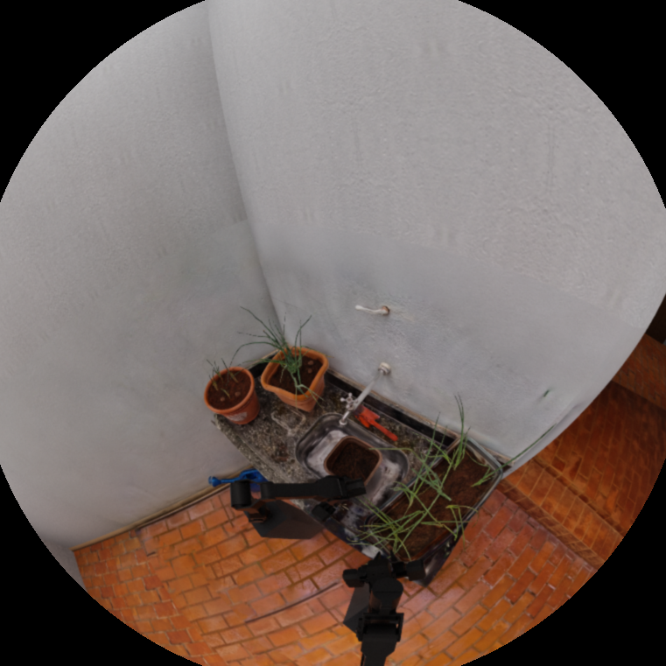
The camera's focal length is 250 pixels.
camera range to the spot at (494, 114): 23.7cm
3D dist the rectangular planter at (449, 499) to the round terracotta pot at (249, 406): 88.9cm
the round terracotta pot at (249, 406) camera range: 103.8cm
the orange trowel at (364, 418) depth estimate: 105.1cm
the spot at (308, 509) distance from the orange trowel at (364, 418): 46.9cm
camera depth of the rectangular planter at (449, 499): 59.1cm
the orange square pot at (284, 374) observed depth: 107.0cm
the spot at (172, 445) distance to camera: 118.0cm
